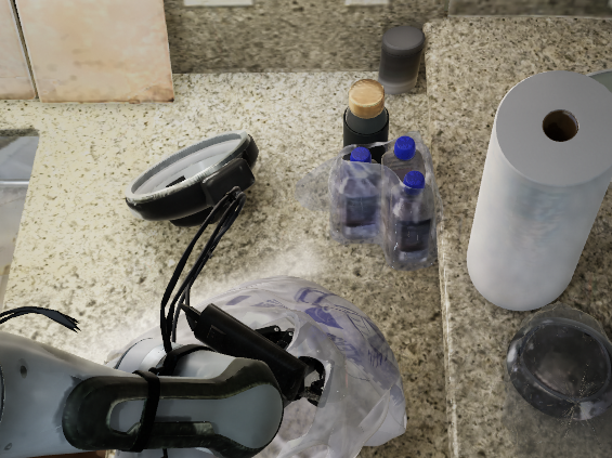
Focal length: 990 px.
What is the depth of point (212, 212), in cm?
104.7
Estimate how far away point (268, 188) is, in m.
1.61
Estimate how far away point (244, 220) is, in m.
1.58
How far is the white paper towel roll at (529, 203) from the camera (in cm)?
132.0
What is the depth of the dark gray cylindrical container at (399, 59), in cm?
169.0
